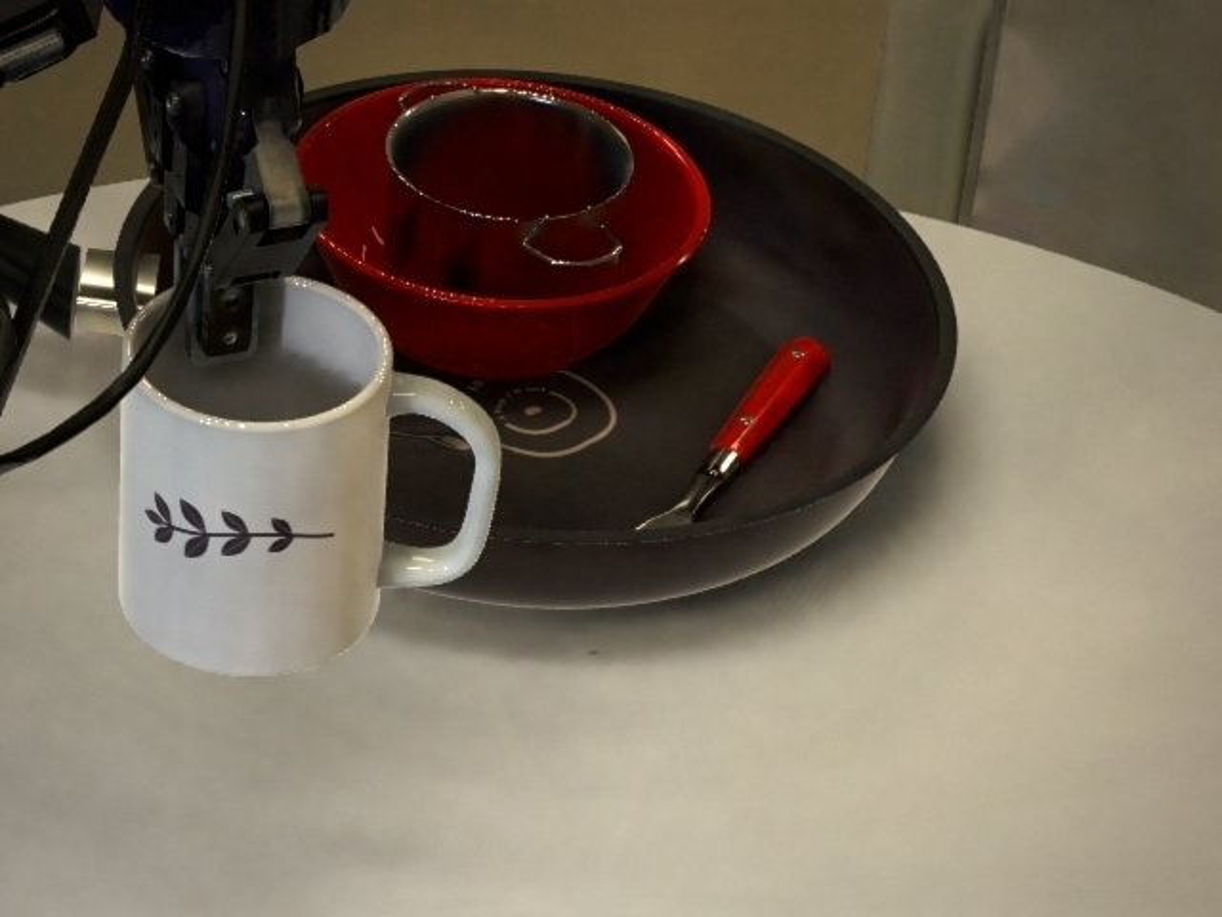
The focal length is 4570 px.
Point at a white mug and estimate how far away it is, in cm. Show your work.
Location: (247, 554)
Edge pixels: (307, 668), (313, 281)
Apparent size = sqrt((313 - 307)**2 + (668 - 281)**2) = 387 px
Real size ~ 11.9 cm
Distance = focal length * real size / apparent size = 4570 * 11.9 / 387 = 140.5 cm
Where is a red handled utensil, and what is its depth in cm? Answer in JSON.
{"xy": [734, 440], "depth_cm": 169.5}
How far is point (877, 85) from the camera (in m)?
2.812
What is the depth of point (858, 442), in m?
1.711
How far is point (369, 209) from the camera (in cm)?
178.2
